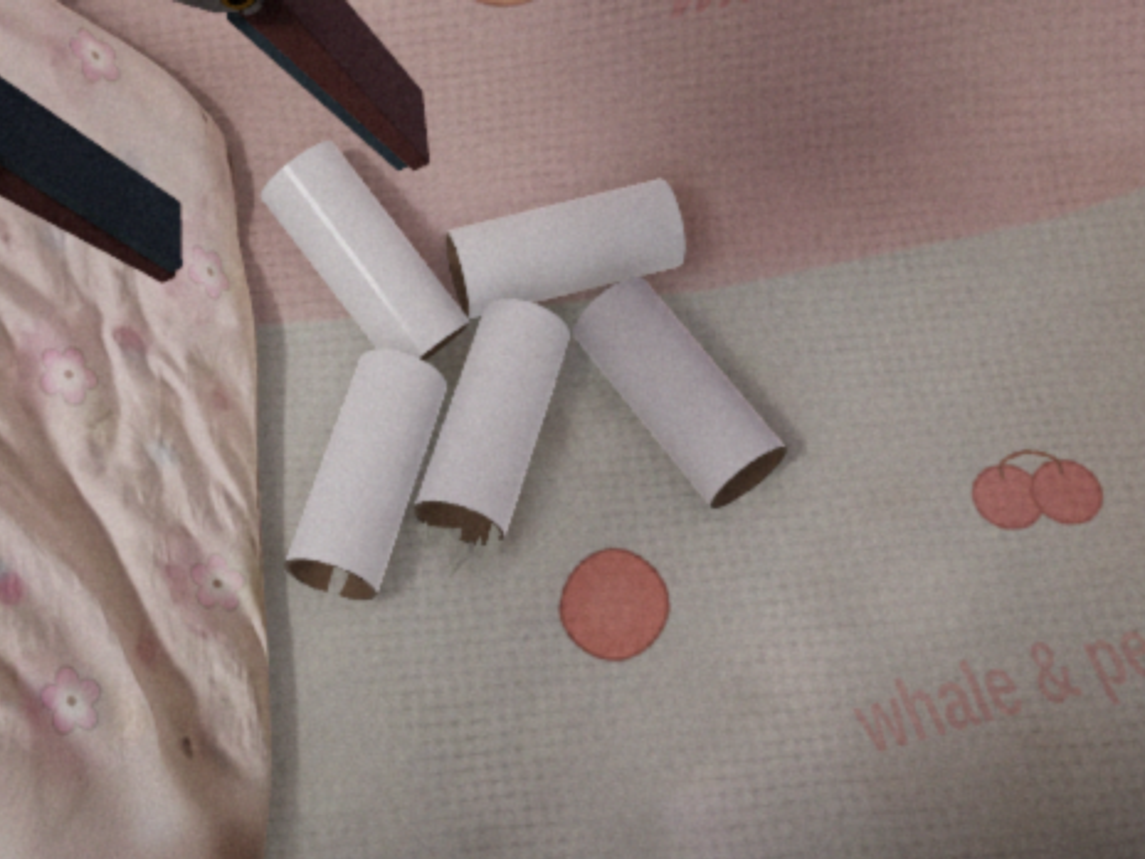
### teleop here, will the white paper tube seen at (x=637, y=324) fit between the pads at 8 cm open? Reply YES or NO.
YES

### camera to the white paper tube seen at (x=637, y=324) distance pls
approx. 62.2 cm

### What is the length of the white paper tube seen at (x=637, y=324) at its widest or tallest, whichever is longer?
approx. 10.9 cm

